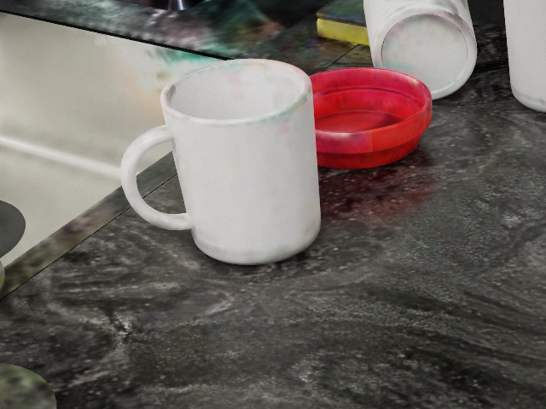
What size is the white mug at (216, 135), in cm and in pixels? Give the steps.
Real size: about 11.0 cm
Endpoints: (211, 63), (225, 262)
Size in the image = sqrt((225 - 211)^2 + (262 - 63)^2) = 199 px
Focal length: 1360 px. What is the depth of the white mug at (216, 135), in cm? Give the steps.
Distance from the camera = focal length * real size / size in the image = 1360 * 11.0 / 199 = 75.2 cm
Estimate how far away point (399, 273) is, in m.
0.722
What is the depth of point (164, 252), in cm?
76.3
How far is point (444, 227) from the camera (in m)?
0.758
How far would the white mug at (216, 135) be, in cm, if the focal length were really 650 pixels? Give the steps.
Distance from the camera = focal length * real size / size in the image = 650 * 11.0 / 199 = 35.9 cm
